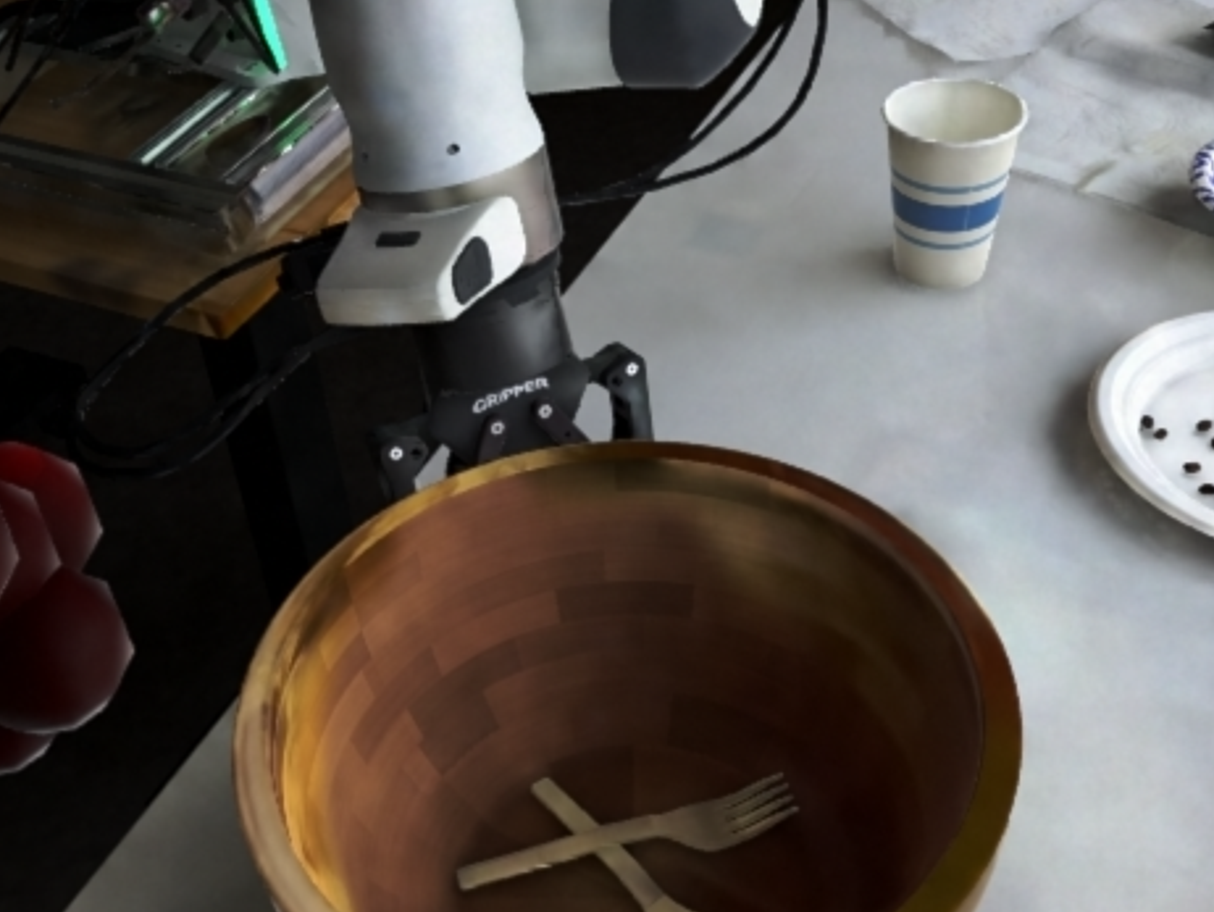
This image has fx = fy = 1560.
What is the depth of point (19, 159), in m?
1.17
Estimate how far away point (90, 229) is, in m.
1.19
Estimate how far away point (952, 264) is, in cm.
101.6
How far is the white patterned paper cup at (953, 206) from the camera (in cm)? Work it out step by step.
Physical size ≈ 13.7 cm
Endpoints: (953, 76), (953, 289)
Size in the image = 289 − 76 = 213 px
Depth = focal length × physical size / size in the image = 1560 × 13.7 / 213 = 100.3 cm
